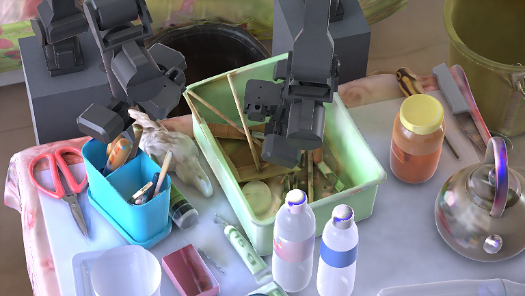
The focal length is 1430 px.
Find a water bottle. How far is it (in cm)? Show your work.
Location: (301, 220)
Opposite edges: (273, 239), (314, 242)
Span in pixels = sqrt((314 - 273)**2 + (242 - 239)**2) = 41 px
Actual span ~ 6.3 cm
Distance = focal length * actual span / span in pixels = 1430 * 6.3 / 41 = 219.7 cm
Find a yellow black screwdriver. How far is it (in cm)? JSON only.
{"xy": [410, 83], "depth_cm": 251.4}
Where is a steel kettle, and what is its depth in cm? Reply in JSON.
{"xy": [502, 238], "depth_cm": 227.6}
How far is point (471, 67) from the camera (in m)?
2.90
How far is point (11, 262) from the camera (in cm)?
285.9
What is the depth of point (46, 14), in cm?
234.1
